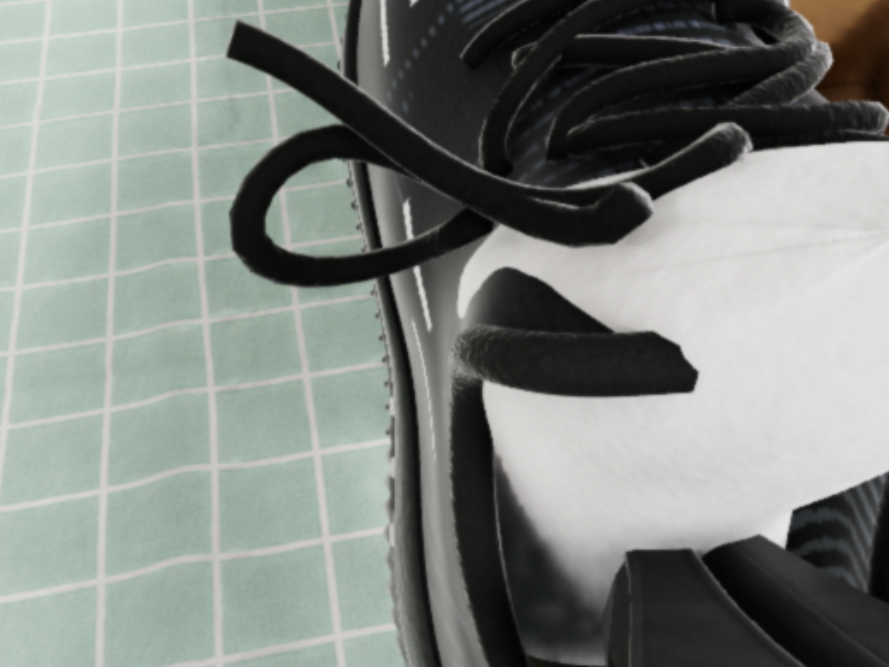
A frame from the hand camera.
Distance from the claw tips to the black shoe @ <657, 24> is estimated at 3 inches.
